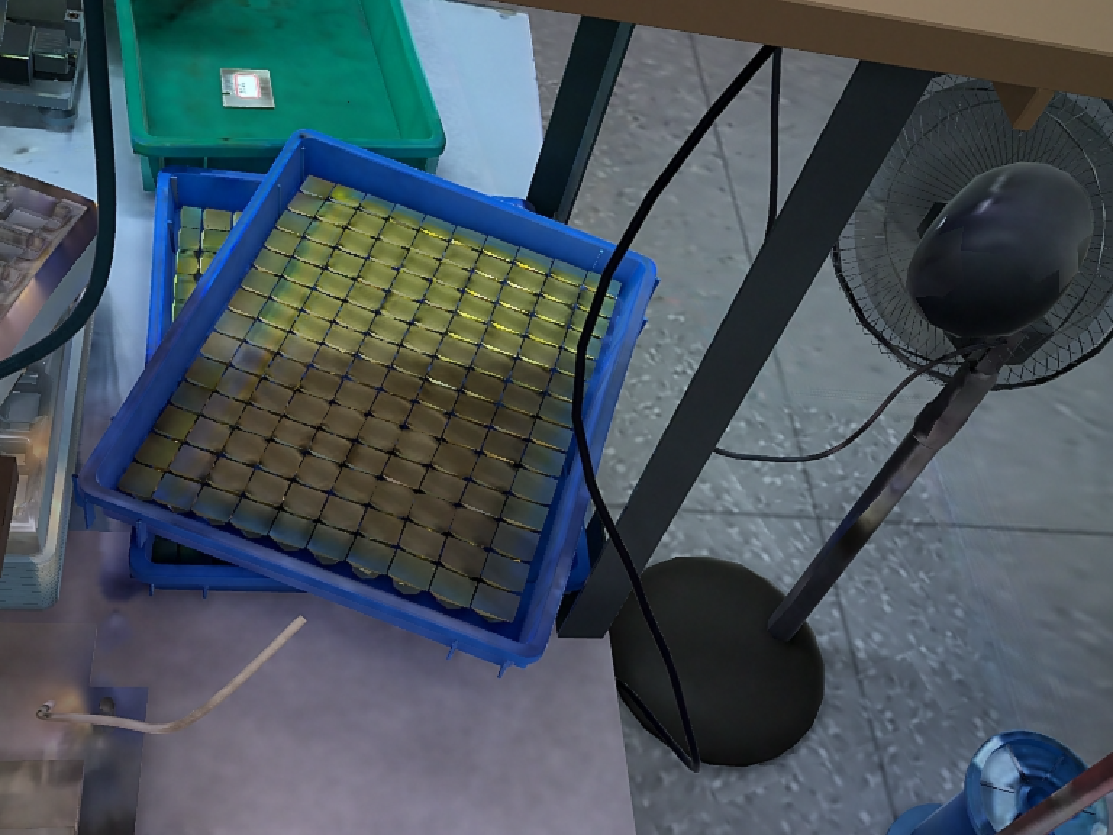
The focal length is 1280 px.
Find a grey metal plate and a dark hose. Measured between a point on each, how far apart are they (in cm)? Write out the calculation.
Grey metal plate: at (236, 86), depth ≈ 131.6 cm
Dark hose: at (105, 152), depth ≈ 70.7 cm
Offset across the image ≈ 21.0 cm
Depth offset = 131.6 − 70.7 = 60.9 cm
Distance = √(offset across the image² + depth offset²) = √(21.0² + 60.9²) = 64.4 cm
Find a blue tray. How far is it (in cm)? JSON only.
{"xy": [357, 364], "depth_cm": 106.4}
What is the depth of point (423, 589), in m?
0.947
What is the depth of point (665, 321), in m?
2.315
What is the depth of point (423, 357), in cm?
108.5
